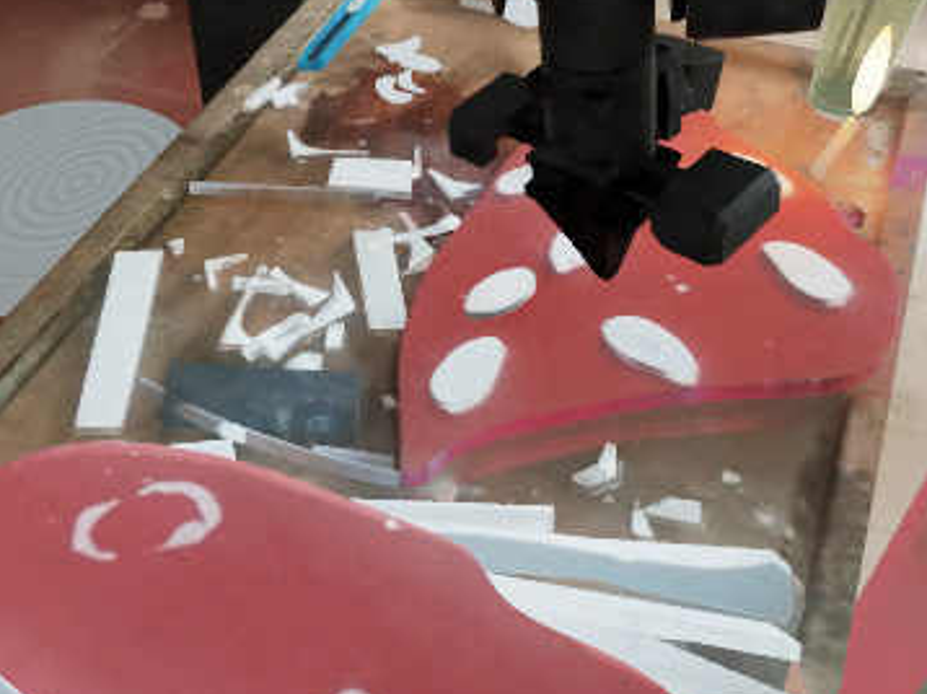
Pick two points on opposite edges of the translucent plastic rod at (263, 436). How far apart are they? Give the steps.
Actual size: about 16.2 cm
Edges: (135, 389), (398, 486)
Apparent size = sqrt((398 - 135)^2 + (486 - 389)^2) = 280 px
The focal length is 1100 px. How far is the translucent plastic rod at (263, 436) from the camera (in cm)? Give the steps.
Distance = focal length * actual size / apparent size = 1100 * 16.2 / 280 = 63.6 cm
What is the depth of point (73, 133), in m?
1.02
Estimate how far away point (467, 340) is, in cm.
65.2
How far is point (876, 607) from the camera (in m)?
0.73
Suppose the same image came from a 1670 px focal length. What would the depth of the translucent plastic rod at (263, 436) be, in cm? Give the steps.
Distance = focal length * actual size / apparent size = 1670 * 16.2 / 280 = 96.6 cm
